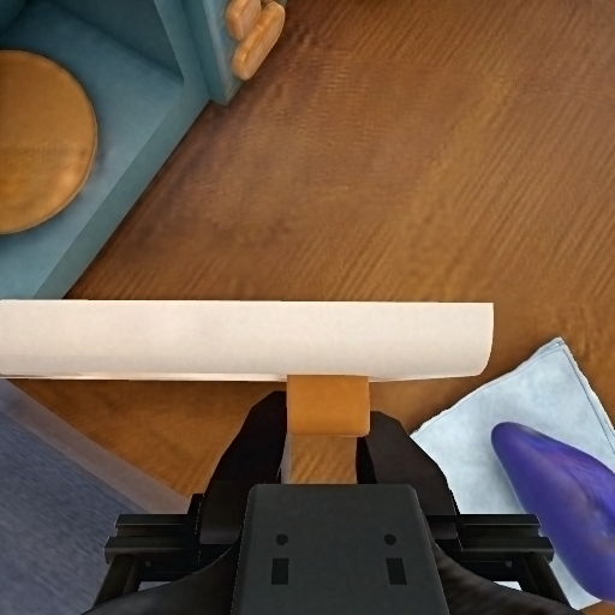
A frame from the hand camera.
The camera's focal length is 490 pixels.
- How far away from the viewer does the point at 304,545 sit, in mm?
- 72 millimeters
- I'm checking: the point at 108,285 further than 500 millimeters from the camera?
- no
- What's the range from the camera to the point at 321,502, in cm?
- 8 centimeters
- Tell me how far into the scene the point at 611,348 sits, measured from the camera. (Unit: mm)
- 236 millimeters
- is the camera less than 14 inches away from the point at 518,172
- yes
